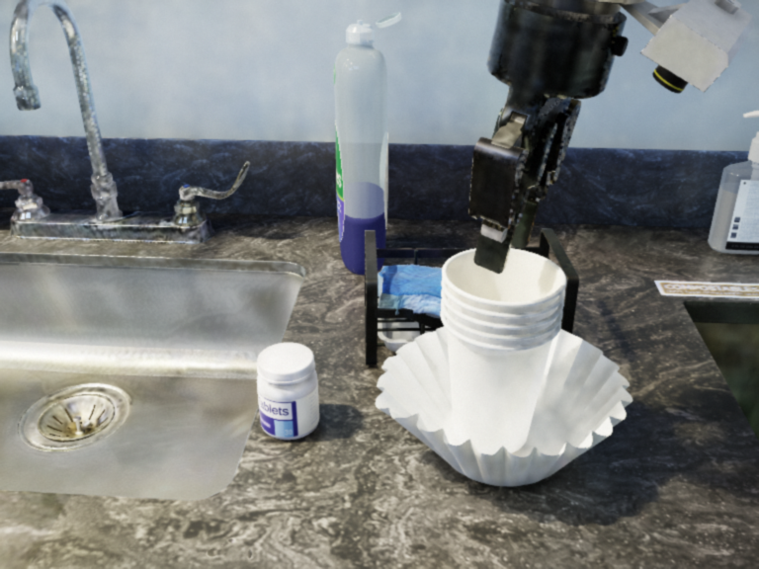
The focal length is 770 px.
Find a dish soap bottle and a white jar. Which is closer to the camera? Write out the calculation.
Dish soap bottle: pixel (362, 123), depth ≈ 78.8 cm
White jar: pixel (289, 405), depth ≈ 59.5 cm
Compare the depths: 59.5 < 78.8
Answer: white jar
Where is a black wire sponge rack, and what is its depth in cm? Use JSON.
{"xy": [386, 317], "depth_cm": 67.5}
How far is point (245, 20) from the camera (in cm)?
92.1
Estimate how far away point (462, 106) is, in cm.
94.9
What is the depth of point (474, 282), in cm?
59.1
